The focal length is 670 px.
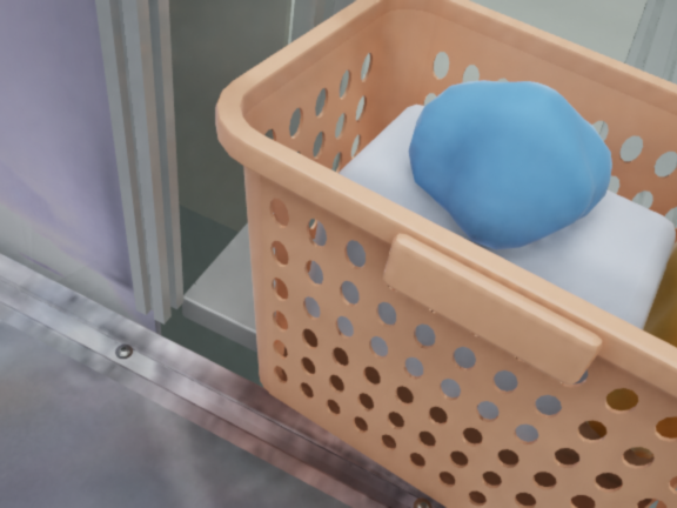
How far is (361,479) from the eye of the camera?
369mm

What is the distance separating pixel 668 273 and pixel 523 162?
0.082 metres

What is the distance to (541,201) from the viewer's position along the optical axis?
0.223 m

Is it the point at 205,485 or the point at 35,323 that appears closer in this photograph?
the point at 205,485

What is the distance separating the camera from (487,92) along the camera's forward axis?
239 mm

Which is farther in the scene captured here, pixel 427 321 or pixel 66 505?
pixel 66 505

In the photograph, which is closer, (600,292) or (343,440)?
(600,292)

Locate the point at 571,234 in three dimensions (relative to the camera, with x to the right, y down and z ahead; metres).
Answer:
(0.088, -0.007, 0.253)

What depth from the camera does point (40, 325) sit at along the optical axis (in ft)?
1.296

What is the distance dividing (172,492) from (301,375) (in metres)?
0.086

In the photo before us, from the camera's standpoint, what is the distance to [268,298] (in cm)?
30.9

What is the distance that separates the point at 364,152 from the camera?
272mm

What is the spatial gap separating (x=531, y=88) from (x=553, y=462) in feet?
0.478

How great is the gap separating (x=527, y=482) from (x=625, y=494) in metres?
0.044

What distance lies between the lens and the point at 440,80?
1.179ft

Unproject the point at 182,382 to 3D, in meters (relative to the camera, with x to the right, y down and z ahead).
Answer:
(-0.091, 0.075, 0.395)

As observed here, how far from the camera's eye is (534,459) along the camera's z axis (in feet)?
0.896
